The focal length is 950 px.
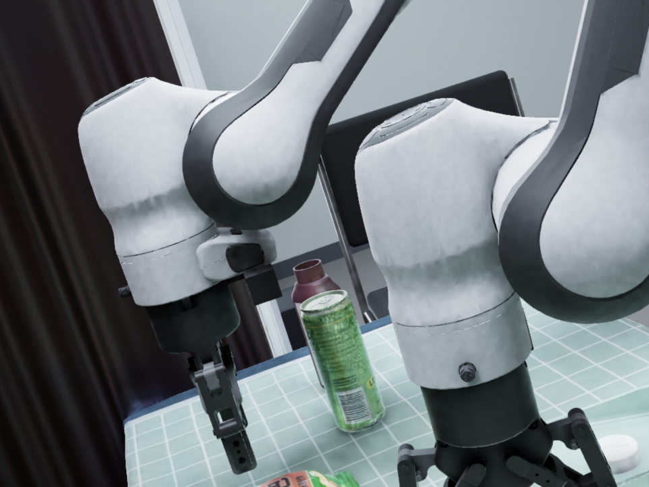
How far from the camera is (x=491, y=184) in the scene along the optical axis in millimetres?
604

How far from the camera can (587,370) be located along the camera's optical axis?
3.294 ft

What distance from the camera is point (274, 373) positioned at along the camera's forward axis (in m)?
1.26

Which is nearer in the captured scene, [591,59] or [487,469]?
[591,59]

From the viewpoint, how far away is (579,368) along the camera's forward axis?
1.01 metres

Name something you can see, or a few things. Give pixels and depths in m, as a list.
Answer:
- green drink can [334,316]: 0.992 m

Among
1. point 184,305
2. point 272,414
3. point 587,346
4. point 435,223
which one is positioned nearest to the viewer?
point 435,223

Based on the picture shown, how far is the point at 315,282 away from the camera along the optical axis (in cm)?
110.5

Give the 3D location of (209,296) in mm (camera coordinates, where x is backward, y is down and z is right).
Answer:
(-799, 45, -97)

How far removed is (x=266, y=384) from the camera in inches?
48.70

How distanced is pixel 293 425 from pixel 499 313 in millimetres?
532

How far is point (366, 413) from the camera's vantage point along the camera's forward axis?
1.02 metres

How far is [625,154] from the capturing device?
0.49m

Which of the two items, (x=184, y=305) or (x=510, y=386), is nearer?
(x=510, y=386)

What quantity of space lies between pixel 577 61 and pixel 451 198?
0.402 ft

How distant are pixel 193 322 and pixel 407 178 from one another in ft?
0.94

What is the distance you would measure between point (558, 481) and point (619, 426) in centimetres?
24.0

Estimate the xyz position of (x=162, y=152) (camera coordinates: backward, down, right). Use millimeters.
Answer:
(-765, -74, -131)
